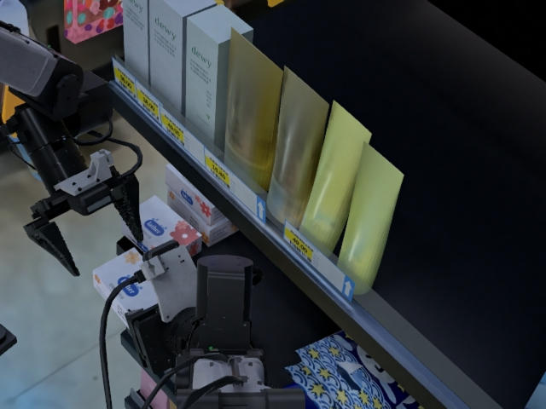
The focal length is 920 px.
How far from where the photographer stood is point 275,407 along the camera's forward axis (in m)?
0.64

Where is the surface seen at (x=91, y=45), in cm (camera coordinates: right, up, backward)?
(-54.3, 47.6, -275.1)

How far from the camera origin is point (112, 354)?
241.3 centimetres

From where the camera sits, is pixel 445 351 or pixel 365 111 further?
pixel 365 111

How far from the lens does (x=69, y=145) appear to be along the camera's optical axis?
3.639 feet

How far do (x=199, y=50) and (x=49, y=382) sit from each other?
5.410 feet

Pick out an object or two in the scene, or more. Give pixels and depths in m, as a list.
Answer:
- tube (385, 187): 0.764 m

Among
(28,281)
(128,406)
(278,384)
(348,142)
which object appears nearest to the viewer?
(348,142)

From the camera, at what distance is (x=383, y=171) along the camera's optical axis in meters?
0.76

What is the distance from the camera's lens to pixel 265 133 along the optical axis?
875mm

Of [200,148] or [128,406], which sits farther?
[128,406]

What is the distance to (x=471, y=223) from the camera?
94.0 centimetres

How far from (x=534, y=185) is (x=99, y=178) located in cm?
48.3

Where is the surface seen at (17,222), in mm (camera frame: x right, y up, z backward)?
(-745, -53, -2680)

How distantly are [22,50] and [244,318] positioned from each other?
0.37 metres

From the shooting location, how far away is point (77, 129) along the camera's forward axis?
1146 millimetres

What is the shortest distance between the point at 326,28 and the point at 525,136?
280 mm

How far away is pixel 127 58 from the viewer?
101.0cm
